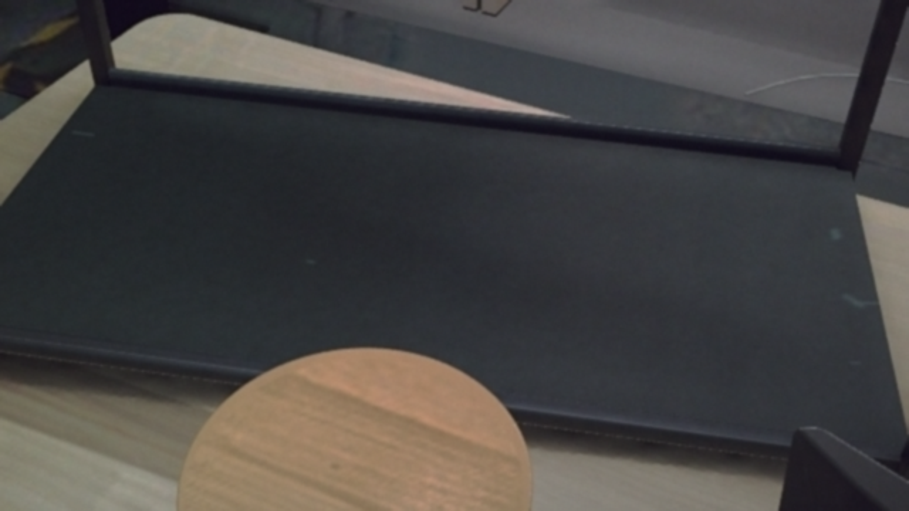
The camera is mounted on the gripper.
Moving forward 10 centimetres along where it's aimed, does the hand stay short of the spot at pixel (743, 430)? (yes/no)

Yes

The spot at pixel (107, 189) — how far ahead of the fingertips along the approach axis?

36.3 centimetres

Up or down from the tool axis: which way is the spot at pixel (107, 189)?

Down

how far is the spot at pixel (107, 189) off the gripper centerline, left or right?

Left 15.4 centimetres

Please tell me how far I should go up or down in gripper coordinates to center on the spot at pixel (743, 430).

Down 17.2 centimetres

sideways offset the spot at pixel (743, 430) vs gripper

Right 11.3 centimetres

